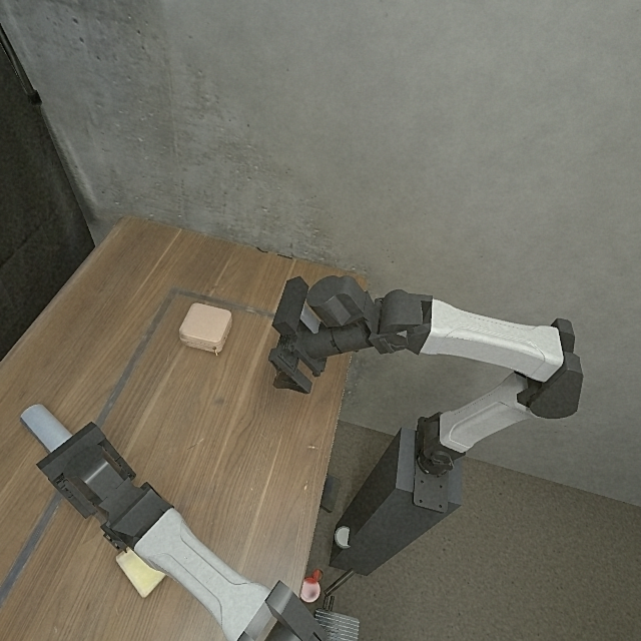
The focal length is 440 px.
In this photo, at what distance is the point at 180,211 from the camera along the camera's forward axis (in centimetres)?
125.6

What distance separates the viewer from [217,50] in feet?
2.980

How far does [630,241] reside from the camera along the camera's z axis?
101.0 cm

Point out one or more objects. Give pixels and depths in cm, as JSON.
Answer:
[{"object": "pink jewelry box", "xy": [210, 328], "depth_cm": 103.2}, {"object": "long silver cylinder", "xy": [54, 433], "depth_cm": 82.2}]

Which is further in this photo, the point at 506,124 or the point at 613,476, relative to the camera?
the point at 613,476

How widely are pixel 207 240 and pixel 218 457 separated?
643 mm

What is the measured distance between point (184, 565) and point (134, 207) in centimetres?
104.4

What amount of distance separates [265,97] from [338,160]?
0.676 ft

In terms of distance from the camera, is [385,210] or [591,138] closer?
[591,138]

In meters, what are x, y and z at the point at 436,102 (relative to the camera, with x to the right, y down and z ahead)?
(0.231, -0.436, 0.886)

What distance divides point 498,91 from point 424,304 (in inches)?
19.99

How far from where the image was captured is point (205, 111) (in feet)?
3.326

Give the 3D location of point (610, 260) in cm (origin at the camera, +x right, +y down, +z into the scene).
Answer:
(69.2, -14.2, 105.8)

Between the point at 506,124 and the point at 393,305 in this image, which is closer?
the point at 393,305

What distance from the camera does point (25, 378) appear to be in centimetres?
94.0

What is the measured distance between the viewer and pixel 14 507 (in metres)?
0.788

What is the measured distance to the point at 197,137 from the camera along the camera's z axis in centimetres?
106.8

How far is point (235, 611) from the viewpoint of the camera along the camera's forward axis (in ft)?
1.630
